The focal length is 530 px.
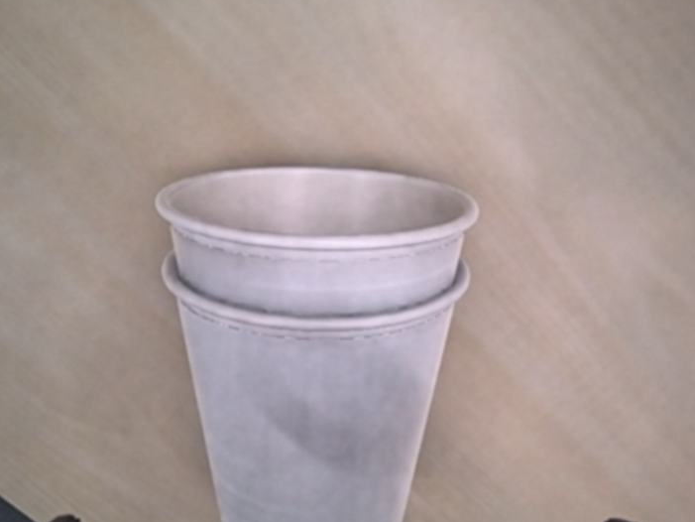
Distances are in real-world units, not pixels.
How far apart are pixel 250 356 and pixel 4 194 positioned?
13.2cm

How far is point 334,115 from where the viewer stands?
0.631ft

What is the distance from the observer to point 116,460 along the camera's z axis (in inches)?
8.59

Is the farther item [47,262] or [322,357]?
[47,262]

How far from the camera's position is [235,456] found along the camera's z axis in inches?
5.71

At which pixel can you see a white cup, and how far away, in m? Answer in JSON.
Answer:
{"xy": [311, 432], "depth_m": 0.133}

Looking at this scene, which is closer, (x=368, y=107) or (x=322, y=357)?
(x=322, y=357)

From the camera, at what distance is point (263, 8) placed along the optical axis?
0.18 meters

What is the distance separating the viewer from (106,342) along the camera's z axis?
0.681 feet

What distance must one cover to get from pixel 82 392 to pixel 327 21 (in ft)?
0.56

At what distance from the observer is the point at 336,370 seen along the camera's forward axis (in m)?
0.12

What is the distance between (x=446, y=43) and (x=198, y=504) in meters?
0.21

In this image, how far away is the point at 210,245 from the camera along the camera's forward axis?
4.78 inches

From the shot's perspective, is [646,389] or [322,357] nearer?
[322,357]

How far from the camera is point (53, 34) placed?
7.25 inches

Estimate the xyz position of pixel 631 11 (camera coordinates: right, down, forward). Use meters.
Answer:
(0.100, -0.088, 0.188)

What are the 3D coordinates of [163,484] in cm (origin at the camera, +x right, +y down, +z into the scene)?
(-7.8, 9.5, 22.1)

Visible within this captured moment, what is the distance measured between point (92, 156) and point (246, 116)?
5.8 cm
